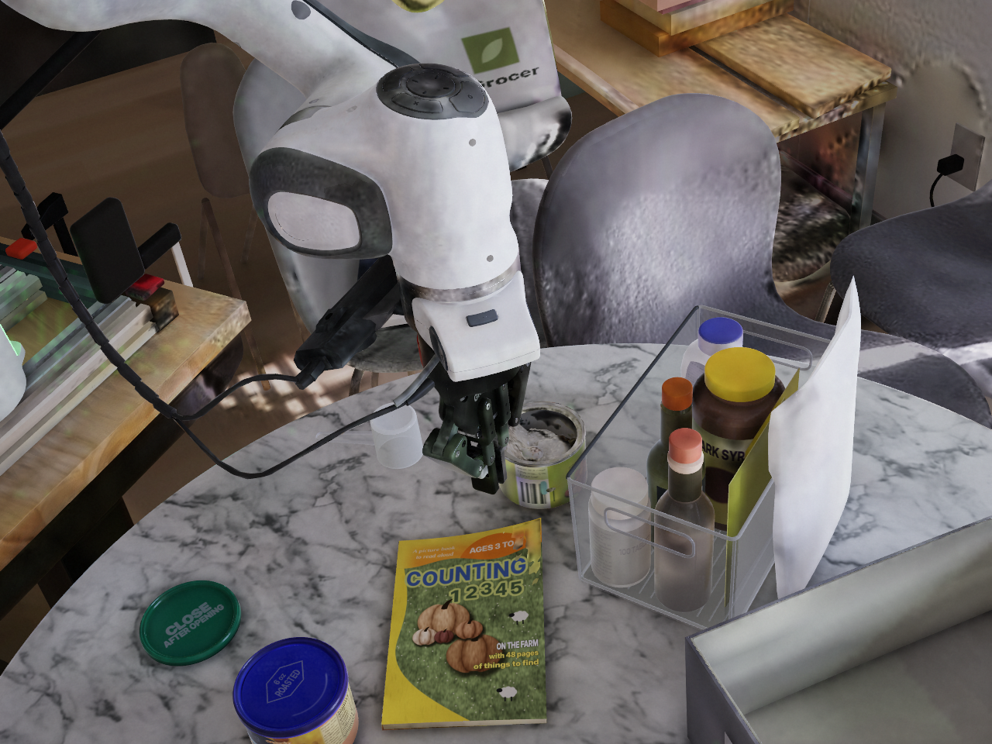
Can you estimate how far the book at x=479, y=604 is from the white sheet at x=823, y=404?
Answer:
Approximately 334 millimeters.
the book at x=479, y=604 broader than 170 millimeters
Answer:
No.
